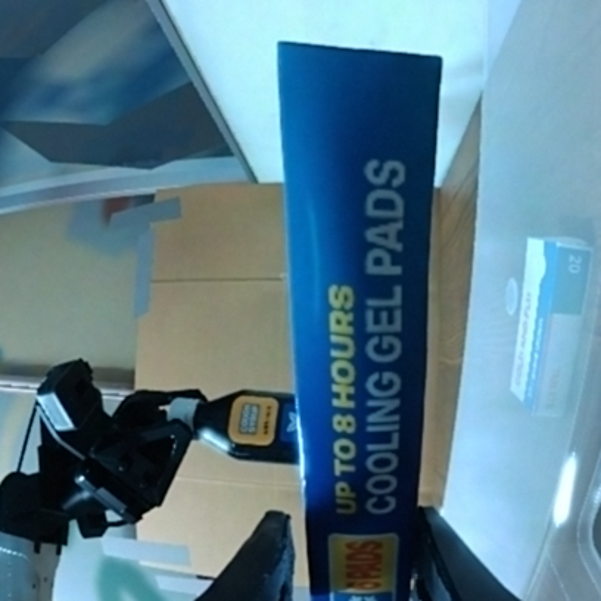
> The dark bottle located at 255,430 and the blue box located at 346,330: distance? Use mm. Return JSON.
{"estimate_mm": 240}
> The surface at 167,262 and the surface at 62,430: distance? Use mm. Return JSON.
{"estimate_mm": 618}
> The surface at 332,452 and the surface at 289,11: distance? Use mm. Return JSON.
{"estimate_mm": 489}
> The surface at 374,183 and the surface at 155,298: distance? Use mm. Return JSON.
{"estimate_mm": 879}
